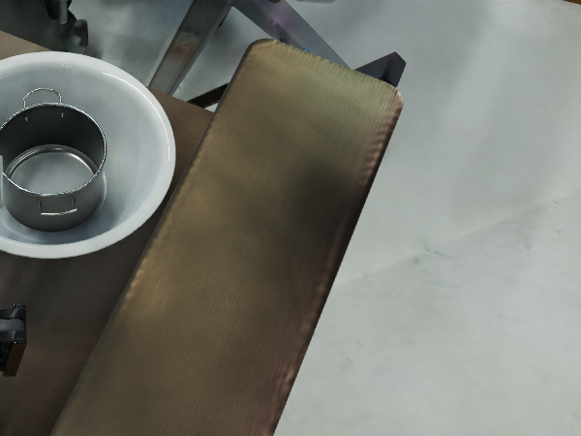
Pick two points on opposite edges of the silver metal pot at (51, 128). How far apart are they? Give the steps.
Physical span ≈ 10.9 cm
Edge pixels: (13, 216), (87, 114)
Span in pixels = √((87 - 13)² + (216 - 114)²) = 126 px
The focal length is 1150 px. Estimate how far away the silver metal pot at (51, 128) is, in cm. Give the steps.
Distance from the camera = focal length × physical span / span in pixels = 1150 × 10.9 / 126 = 99.5 cm
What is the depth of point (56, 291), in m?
0.979
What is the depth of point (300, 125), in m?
0.934
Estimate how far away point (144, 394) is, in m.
0.800
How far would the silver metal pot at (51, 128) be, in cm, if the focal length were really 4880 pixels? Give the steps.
Distance from the camera = focal length × physical span / span in pixels = 4880 × 10.9 / 126 = 422.2 cm
